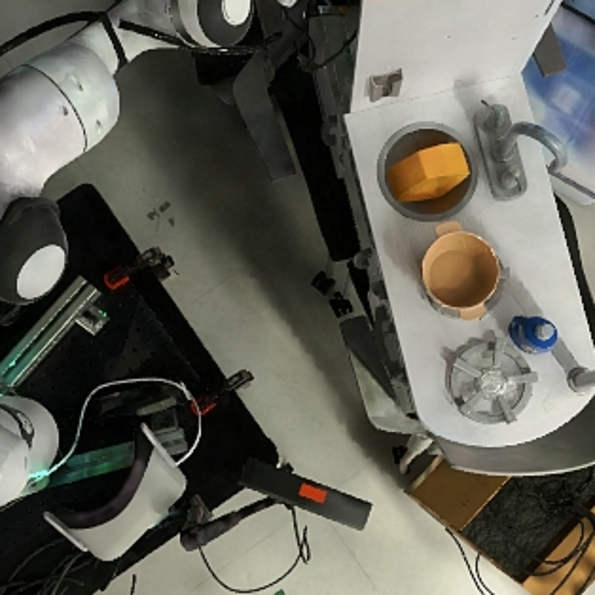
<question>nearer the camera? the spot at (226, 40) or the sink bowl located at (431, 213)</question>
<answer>the spot at (226, 40)</answer>
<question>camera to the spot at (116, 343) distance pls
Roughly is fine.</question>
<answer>5 feet</answer>
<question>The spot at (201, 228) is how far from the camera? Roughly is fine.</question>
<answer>8 feet</answer>
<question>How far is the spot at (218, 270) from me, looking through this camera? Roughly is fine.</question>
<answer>8 feet</answer>
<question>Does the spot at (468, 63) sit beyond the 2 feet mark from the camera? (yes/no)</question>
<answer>yes</answer>
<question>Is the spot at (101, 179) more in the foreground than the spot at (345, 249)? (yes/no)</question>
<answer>no</answer>
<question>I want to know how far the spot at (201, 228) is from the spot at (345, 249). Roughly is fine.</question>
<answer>2 feet</answer>
